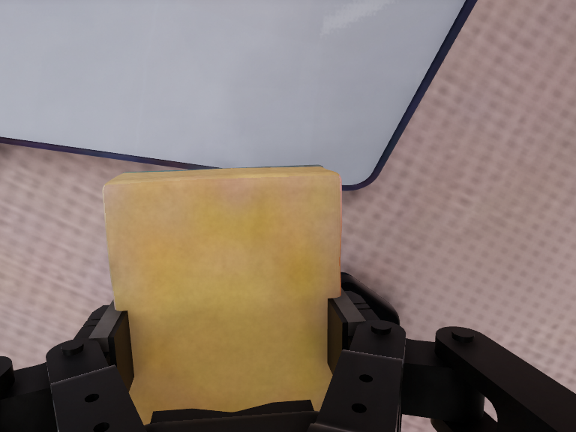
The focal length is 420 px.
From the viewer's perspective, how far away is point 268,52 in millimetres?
173

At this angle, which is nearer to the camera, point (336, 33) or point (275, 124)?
point (336, 33)

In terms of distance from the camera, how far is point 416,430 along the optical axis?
31.9 centimetres

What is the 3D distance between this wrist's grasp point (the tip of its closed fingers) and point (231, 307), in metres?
0.021

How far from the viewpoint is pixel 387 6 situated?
0.527ft

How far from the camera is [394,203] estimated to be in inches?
11.03

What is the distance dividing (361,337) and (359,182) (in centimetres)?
13.8

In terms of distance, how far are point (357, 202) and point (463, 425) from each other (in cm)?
18.2

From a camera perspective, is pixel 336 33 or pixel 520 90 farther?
pixel 520 90

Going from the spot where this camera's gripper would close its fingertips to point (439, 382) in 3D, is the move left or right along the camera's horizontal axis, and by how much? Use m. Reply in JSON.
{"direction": "right", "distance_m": 0.056}

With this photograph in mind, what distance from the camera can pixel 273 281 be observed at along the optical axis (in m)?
0.128

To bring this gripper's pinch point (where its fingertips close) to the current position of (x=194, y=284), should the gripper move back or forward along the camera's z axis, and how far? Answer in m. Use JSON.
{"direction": "back", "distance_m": 0.023}

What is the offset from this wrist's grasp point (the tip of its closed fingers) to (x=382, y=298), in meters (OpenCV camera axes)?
(0.082, 0.021, 0.138)

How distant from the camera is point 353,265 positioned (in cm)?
28.5

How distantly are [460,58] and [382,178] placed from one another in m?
0.086

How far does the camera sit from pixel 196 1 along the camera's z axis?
0.510 feet

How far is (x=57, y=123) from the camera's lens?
0.643 feet

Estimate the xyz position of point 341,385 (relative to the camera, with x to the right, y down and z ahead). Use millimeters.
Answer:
(10, 31, 78)

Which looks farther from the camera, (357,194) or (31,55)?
(357,194)

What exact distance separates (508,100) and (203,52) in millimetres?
202

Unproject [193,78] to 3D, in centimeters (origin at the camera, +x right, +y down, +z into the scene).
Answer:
(-4.1, -6.0, 18.0)

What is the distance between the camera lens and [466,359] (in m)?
0.096

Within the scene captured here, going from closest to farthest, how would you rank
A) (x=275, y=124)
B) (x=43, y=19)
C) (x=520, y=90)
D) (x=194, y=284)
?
(x=194, y=284) < (x=43, y=19) < (x=275, y=124) < (x=520, y=90)

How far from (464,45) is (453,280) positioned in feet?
0.495

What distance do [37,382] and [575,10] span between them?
0.334 metres

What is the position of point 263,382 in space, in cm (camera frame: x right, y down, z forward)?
(-0.8, 5.3, 13.4)

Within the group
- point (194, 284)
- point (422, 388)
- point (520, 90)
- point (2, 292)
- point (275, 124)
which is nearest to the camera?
point (422, 388)
